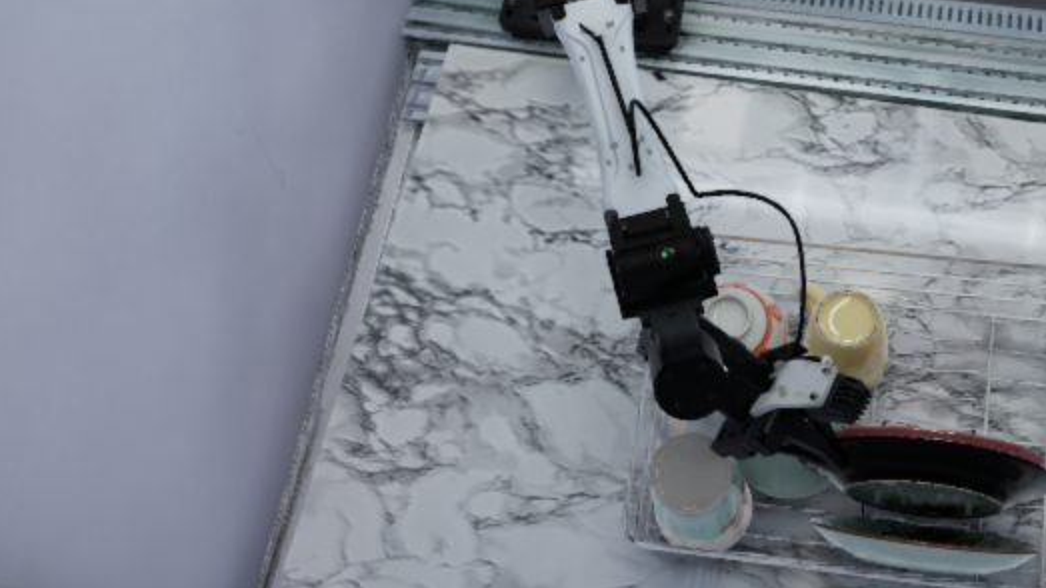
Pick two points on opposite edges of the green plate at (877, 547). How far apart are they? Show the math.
Physical size ≈ 17.0 cm
Edges: (822, 535), (1025, 560)
Size in pixels = sqrt((1025 - 822)^2 + (560 - 535)^2) = 205 px
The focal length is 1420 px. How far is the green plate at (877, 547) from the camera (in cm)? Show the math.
Depth = focal length * physical size / size in pixels = 1420 * 17.0 / 205 = 117.8 cm
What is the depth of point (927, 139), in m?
1.52
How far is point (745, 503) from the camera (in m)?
1.31
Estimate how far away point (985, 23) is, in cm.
156.6
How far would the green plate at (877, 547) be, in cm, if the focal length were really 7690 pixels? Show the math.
Depth = focal length * physical size / size in pixels = 7690 * 17.0 / 205 = 637.7 cm
